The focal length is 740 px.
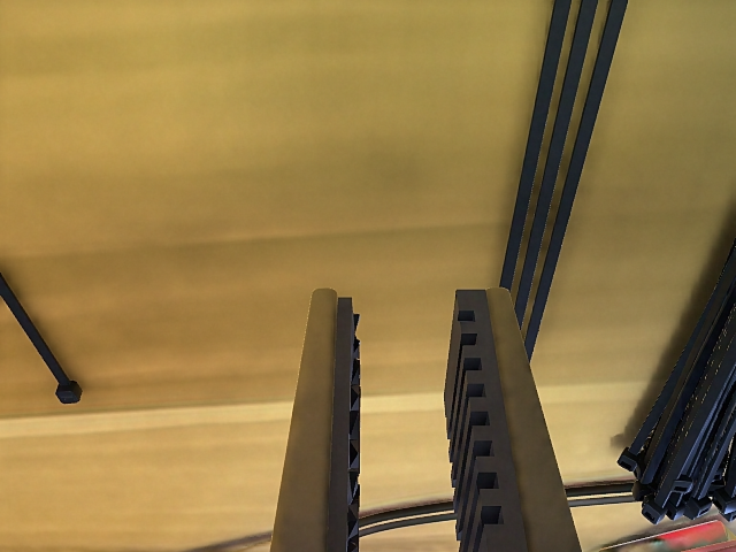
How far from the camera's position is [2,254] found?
0.545 feet

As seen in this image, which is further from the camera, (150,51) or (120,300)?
(120,300)

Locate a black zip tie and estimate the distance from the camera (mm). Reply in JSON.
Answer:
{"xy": [68, 393], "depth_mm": 194}

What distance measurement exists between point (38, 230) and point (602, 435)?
0.162 m

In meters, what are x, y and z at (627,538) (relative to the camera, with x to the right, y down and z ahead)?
(0.092, 0.093, 0.263)

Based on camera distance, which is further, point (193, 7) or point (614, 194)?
point (614, 194)

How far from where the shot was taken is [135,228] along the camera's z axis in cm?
16.1

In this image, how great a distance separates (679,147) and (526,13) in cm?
4.5

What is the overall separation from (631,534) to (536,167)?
0.557ft

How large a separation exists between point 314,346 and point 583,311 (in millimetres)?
106

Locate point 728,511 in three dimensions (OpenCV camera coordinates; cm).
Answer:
(9.3, 6.1, 19.2)

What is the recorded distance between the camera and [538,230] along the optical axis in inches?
6.31

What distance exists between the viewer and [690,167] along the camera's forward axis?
0.152m

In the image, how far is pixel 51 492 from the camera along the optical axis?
0.237m

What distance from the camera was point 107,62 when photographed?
13.4cm

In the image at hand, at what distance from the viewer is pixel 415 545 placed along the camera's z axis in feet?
0.869

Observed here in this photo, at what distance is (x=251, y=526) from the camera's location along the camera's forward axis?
0.831ft

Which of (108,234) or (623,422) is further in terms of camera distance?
(623,422)
